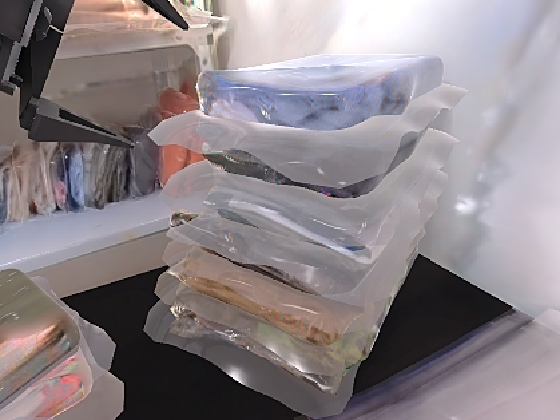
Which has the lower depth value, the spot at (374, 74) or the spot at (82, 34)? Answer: The spot at (374, 74) is nearer the lens.
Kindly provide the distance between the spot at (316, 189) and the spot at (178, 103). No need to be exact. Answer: Looks like 0.77m.
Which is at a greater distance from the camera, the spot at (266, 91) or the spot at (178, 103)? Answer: The spot at (178, 103), I'd say.
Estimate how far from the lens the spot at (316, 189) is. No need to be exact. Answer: Around 0.27m.
